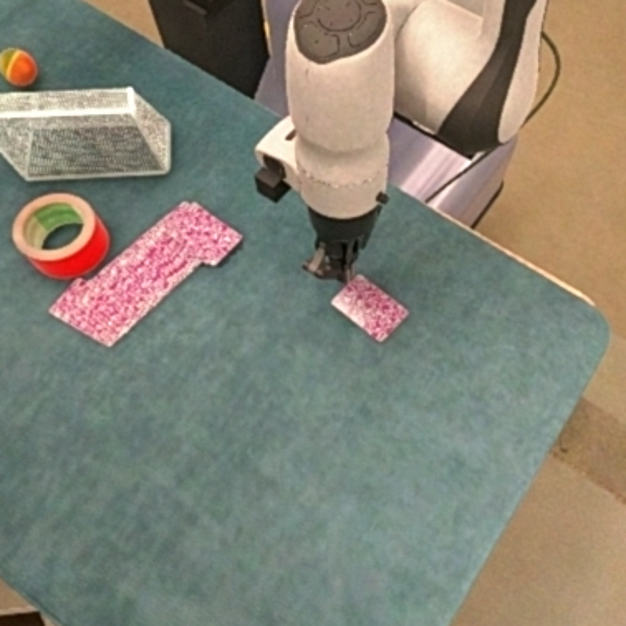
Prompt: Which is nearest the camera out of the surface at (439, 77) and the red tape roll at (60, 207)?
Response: The surface at (439, 77).

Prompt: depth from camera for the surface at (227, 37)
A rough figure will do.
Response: About 42 in.

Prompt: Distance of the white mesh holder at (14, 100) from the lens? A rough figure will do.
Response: About 30 in.

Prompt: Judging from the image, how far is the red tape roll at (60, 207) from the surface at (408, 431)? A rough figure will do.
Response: About 21 in.

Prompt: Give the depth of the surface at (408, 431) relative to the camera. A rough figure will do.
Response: About 26 in.

